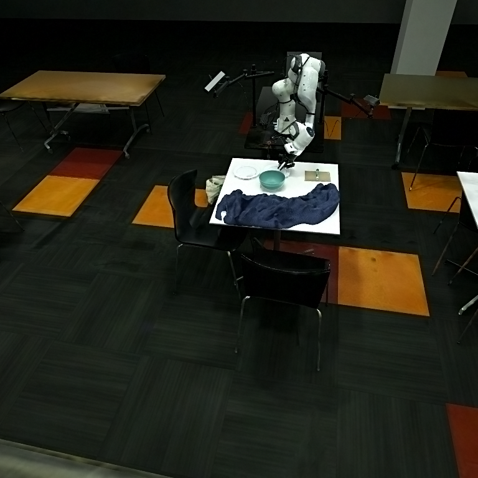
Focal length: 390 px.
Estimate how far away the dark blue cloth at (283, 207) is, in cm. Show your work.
Actual size ≈ 73.2 cm
Opposite edges: (216, 212), (338, 203)
Size in the image = sqrt((338 - 216)^2 + (212 - 203)^2) = 122 px
Depth = focal length * actual size / size in the image = 390 * 73.2 / 122 = 234.0 cm
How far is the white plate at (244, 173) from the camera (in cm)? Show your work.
Actual size ≈ 18.9 cm
Opposite edges: (232, 171), (260, 171)
Size in the image = 260 - 232 = 28 px
Depth = focal length * actual size / size in the image = 390 * 18.9 / 28 = 263.2 cm
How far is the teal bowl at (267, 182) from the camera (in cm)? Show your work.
Actual size ≈ 16.5 cm
Opposite edges: (259, 179), (284, 179)
Size in the image = 284 - 259 = 25 px
Depth = focal length * actual size / size in the image = 390 * 16.5 / 25 = 257.4 cm
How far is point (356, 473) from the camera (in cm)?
194.3
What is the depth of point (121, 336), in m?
2.591
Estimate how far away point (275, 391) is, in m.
2.273
